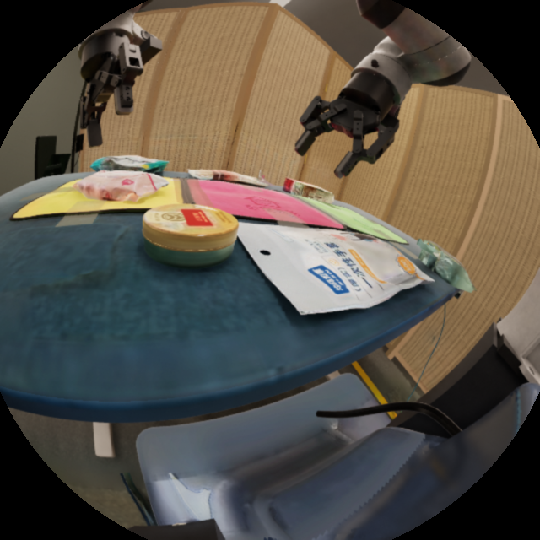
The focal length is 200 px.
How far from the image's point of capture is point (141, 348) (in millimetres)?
73

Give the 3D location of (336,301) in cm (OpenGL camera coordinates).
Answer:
(4.4, -2.1, -13.1)

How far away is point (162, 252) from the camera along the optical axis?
124mm

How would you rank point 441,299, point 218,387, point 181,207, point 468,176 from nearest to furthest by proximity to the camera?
point 218,387 < point 181,207 < point 441,299 < point 468,176

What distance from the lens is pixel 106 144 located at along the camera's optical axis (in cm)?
72.0

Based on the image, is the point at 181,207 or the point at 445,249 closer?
the point at 181,207

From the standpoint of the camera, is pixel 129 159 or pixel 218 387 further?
pixel 129 159

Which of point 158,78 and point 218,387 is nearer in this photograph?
point 218,387

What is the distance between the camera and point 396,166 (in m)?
0.976

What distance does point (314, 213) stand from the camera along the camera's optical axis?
406mm

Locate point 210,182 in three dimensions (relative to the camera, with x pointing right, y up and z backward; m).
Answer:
(-0.134, 0.197, -0.418)

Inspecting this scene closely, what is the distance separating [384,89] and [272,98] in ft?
2.664

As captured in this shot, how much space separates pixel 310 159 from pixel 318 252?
114.2 cm

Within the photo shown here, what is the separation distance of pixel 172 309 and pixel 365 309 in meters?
0.137

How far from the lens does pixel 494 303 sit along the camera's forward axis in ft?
1.649

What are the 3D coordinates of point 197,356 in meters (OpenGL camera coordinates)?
(-0.032, -0.038, -0.080)

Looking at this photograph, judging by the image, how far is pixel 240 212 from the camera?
0.909 ft

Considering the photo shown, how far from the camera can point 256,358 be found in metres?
0.088

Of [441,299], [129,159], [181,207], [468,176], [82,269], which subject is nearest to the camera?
[82,269]

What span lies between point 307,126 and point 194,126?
777 millimetres

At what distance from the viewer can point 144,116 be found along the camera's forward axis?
0.693m

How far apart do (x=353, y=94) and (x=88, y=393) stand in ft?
1.225

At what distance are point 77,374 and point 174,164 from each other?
1.035 metres
